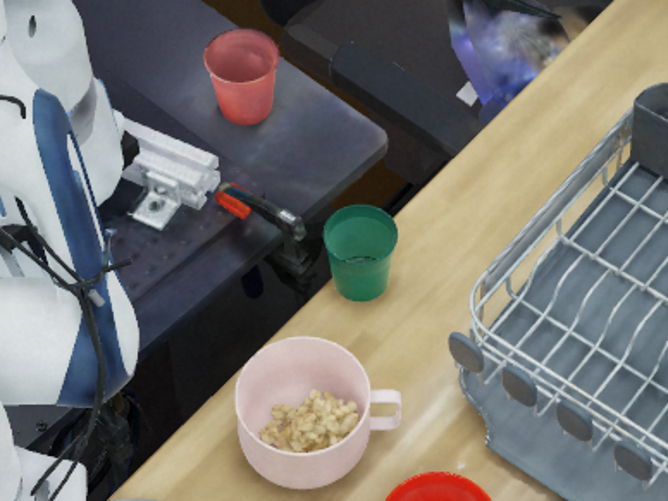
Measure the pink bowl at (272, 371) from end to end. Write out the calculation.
Real span ~ 14.0 cm
Endpoints: (252, 356), (357, 462)
Apparent span = sqrt((357 - 252)**2 + (462 - 356)**2) = 149 px
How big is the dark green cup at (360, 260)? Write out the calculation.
Real span ~ 10.1 cm
Endpoints: (360, 204), (360, 303)
Apparent span = 303 - 204 = 99 px
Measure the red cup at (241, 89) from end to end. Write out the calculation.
Real span ~ 10.4 cm
Endpoints: (241, 27), (241, 123)
Apparent span = 123 - 27 = 96 px
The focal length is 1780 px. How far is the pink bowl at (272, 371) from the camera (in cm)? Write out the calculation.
Distance from the camera = focal length * real span / apparent span = 1780 * 14.0 / 149 = 167.2 cm
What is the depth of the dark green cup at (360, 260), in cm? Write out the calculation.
Distance from the camera = focal length * real span / apparent span = 1780 * 10.1 / 99 = 181.6 cm
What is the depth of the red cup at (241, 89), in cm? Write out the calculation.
Distance from the camera = focal length * real span / apparent span = 1780 * 10.4 / 96 = 192.8 cm
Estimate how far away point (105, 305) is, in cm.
129.7
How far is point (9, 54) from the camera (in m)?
1.22
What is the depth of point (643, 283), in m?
1.79
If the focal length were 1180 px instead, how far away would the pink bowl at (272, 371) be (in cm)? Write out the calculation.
Distance from the camera = focal length * real span / apparent span = 1180 * 14.0 / 149 = 110.9 cm
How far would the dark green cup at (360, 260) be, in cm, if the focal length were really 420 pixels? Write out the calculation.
Distance from the camera = focal length * real span / apparent span = 420 * 10.1 / 99 = 42.8 cm
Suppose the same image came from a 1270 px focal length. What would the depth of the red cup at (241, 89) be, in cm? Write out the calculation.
Distance from the camera = focal length * real span / apparent span = 1270 * 10.4 / 96 = 137.6 cm
